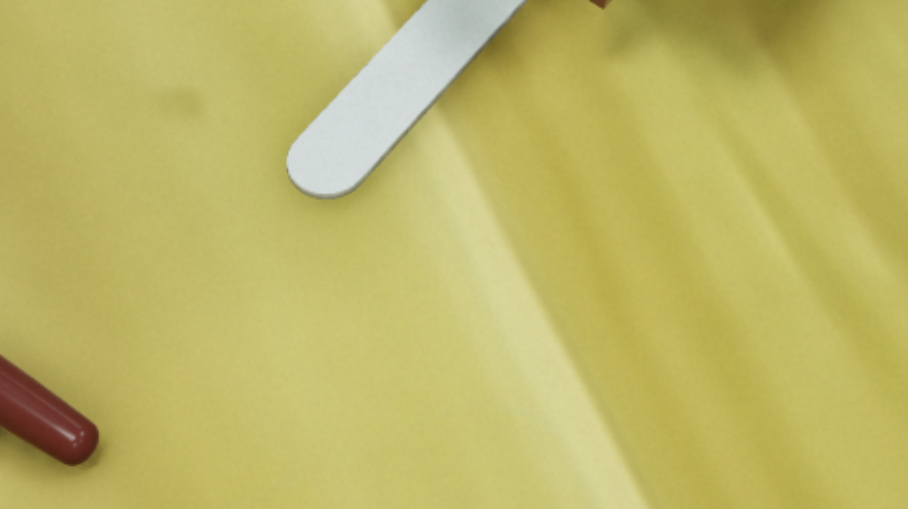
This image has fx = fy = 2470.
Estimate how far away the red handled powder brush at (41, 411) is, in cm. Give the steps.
Actual span ≈ 1.2 cm
Endpoints: (21, 440), (55, 393)
Apparent span = √((55 - 21)² + (440 - 393)²) = 58 px
Depth = focal length · actual span / apparent span = 2470 · 1.2 / 58 = 51.1 cm
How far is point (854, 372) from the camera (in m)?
0.574
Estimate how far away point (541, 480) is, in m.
0.550
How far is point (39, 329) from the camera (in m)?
0.562
